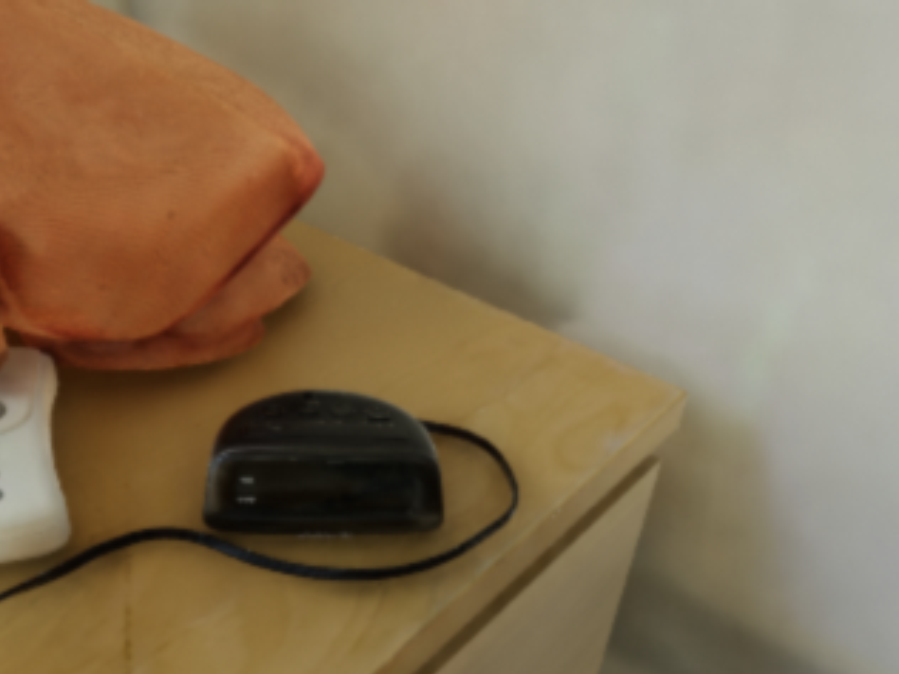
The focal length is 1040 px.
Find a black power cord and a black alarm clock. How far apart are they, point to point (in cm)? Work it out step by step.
Black power cord: pixel (280, 567), depth ≈ 42.5 cm
Black alarm clock: pixel (294, 459), depth ≈ 42.1 cm
Gap in the image plane ≈ 4.5 cm
Depth gap = 42.5 - 42.1 = 0.4 cm
Distance = sqrt(gap in the image plane^2 + depth gap^2) = sqrt(4.5^2 + 0.4^2) = 4.5 cm
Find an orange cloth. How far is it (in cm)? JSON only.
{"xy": [38, 160], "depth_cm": 42.6}
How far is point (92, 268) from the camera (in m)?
0.44
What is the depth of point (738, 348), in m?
0.60
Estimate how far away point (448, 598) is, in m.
0.42
